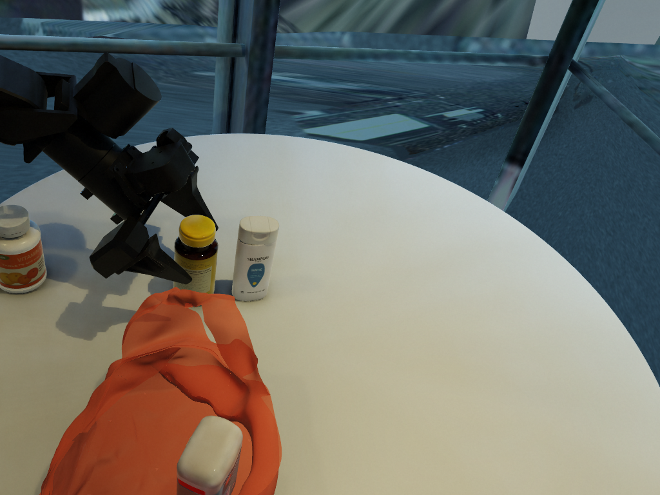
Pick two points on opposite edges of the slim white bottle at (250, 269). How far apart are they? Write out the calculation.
Physical size ≈ 4.6 cm
Endpoints: (233, 268), (271, 272)
Size in the image = sqrt((271 - 233)^2 + (272 - 268)^2) = 38 px
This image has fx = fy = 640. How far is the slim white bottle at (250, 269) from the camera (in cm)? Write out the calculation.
Depth = focal length * physical size / size in the image = 640 * 4.6 / 38 = 77.5 cm
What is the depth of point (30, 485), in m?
0.585
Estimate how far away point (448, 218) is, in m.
1.000
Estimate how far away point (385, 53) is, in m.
1.683
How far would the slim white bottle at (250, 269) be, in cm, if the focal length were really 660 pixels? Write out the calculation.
Depth = focal length * physical size / size in the image = 660 * 4.6 / 38 = 79.9 cm
